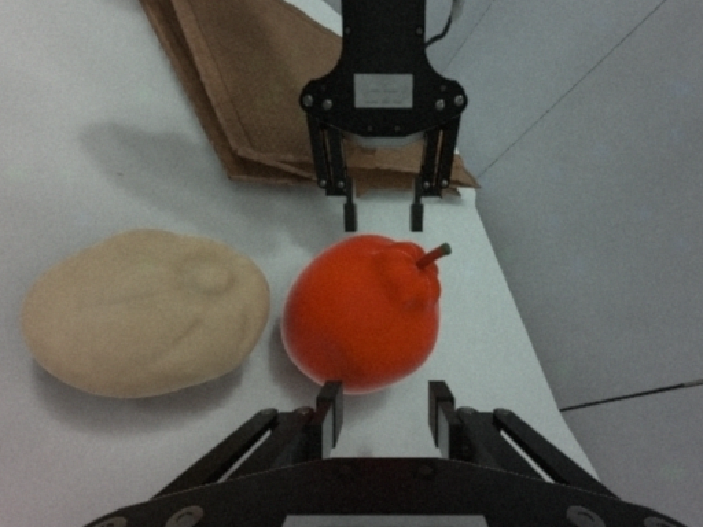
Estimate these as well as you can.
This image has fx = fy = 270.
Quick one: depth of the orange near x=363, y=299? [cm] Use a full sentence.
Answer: Relative to the camera, the orange near x=363, y=299 sits at a depth of 10 centimetres.
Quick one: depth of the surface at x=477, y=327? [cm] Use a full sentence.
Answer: Measured from the camera, the surface at x=477, y=327 is 24 centimetres away.
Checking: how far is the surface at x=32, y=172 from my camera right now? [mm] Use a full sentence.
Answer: The distance from the camera to the surface at x=32, y=172 is 142 millimetres.
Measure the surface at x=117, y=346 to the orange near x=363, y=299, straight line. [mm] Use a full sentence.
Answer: The estimated distance from the orange near x=363, y=299 to the surface at x=117, y=346 is 72 millimetres.
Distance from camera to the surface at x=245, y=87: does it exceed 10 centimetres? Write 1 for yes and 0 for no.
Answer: 1
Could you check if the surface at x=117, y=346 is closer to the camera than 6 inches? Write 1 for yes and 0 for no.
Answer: 1
